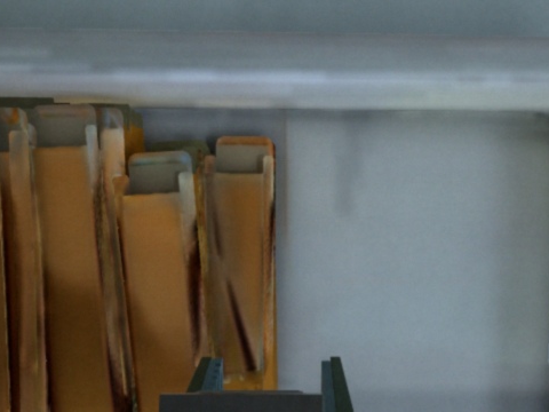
the slim orange-brown box located at <180, 300> depth along approach from the gripper tips (mm): 38
the slim orange-brown box located at <180, 300> above/below tool axis (wrist cam) (mm; use signs: + is up): 17
pixel <438, 246> relative offset (hand frame) (mm; positive means right and up and forward): 77, 27, 82
lateral correction for the slim orange-brown box located at <180, 300>: left
pixel <192, 228> fingertip range (mm): 73
